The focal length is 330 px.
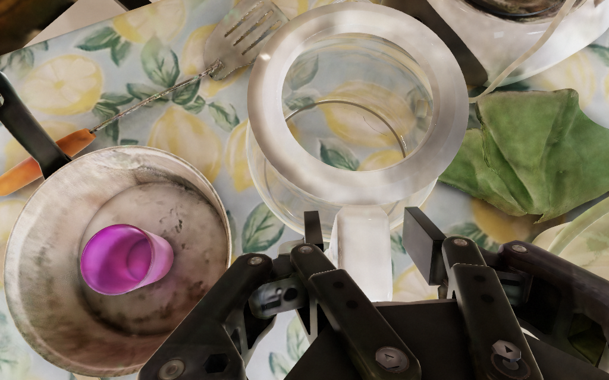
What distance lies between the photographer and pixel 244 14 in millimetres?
304

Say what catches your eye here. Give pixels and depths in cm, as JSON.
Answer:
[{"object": "green cloth", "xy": [568, 159], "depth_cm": 27.1}, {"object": "spatula", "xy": [216, 64], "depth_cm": 31.7}, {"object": "purple cup", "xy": [107, 253], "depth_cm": 26.1}, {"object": "clear round container", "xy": [424, 114], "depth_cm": 26.1}]

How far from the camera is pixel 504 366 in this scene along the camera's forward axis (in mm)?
68

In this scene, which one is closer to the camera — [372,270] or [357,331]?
[357,331]

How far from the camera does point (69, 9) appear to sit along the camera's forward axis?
3.982 feet

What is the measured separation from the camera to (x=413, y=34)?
18.1cm

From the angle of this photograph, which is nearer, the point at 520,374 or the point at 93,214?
the point at 520,374

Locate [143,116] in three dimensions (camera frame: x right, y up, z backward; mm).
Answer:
(-154, 70, -317)

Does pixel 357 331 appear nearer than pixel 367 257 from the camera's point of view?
Yes

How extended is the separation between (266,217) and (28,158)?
20.9 centimetres

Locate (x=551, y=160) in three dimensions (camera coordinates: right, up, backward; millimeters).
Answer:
(201, 24, -270)

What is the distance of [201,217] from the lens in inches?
11.60

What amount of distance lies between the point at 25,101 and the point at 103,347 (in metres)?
0.247

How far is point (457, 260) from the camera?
0.113 m

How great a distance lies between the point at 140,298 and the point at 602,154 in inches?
16.29

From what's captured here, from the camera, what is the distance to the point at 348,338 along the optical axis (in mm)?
78

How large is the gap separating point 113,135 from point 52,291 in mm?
143

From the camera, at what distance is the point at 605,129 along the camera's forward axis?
11.37 inches
